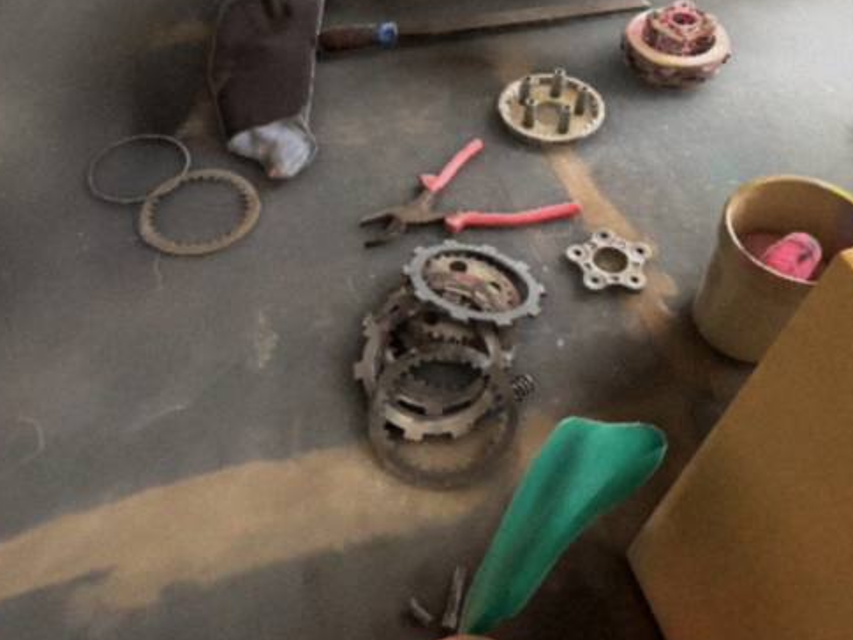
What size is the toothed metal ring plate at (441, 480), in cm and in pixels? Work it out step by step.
Physical size ≈ 11.1 cm
Opposite edges: (368, 415), (518, 415)
Apparent size = 518 − 368 = 150 px
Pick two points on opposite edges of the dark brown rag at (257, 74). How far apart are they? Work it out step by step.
Physical size ≈ 11.2 cm
Opposite edges: (208, 72), (313, 77)
Apparent size = √((313 − 208)² + (77 − 72)²) = 105 px
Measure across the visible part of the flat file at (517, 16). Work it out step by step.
Physical size ≈ 39.2 cm
Opposite edges: (317, 42), (646, 1)
Apparent size = √((646 − 317)² + (42 − 1)²) = 332 px
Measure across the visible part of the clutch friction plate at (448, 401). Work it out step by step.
Physical size ≈ 6.8 cm
Opposite edges: (393, 399), (482, 394)
Apparent size = √((482 − 393)² + (399 − 394)²) = 89 px
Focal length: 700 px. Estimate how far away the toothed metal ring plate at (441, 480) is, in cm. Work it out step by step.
Distance from the camera = focal length × physical size / apparent size = 700 × 11.1 / 150 = 51.8 cm
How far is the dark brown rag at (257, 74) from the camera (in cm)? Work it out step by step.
Distance from the camera = focal length × physical size / apparent size = 700 × 11.2 / 105 = 74.7 cm
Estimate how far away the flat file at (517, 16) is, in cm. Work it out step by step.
Distance from the camera = focal length × physical size / apparent size = 700 × 39.2 / 332 = 82.7 cm
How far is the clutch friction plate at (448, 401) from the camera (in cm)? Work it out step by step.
Distance from the camera = focal length × physical size / apparent size = 700 × 6.8 / 89 = 53.5 cm
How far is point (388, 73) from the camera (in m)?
0.76
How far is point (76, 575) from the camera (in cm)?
46.6
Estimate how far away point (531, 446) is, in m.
0.52
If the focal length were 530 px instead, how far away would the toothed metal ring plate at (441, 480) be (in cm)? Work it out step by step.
Distance from the camera = focal length × physical size / apparent size = 530 × 11.1 / 150 = 39.2 cm
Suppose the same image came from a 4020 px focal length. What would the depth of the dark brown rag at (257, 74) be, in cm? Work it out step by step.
Distance from the camera = focal length × physical size / apparent size = 4020 × 11.2 / 105 = 428.8 cm
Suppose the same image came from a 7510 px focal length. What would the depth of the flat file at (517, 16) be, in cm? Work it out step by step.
Distance from the camera = focal length × physical size / apparent size = 7510 × 39.2 / 332 = 886.7 cm
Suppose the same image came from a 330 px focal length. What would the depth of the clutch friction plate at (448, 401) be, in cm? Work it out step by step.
Distance from the camera = focal length × physical size / apparent size = 330 × 6.8 / 89 = 25.2 cm
